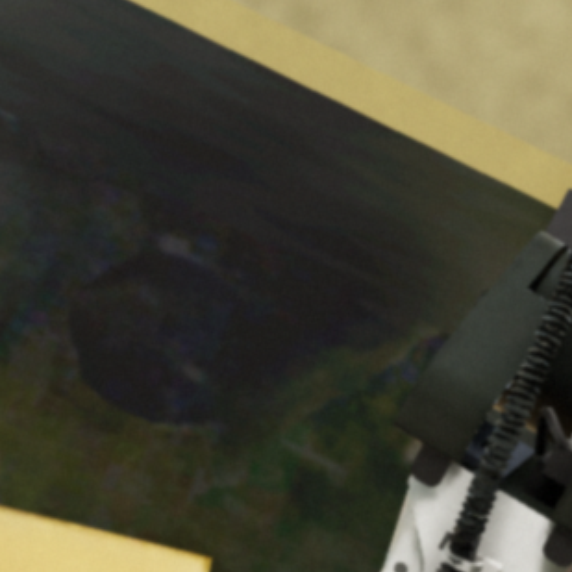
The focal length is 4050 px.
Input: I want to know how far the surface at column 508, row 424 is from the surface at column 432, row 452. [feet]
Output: 0.1 feet
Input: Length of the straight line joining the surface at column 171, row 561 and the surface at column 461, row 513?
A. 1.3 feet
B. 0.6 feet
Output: A
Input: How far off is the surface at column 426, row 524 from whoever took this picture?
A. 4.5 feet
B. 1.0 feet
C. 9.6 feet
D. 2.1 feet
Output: A
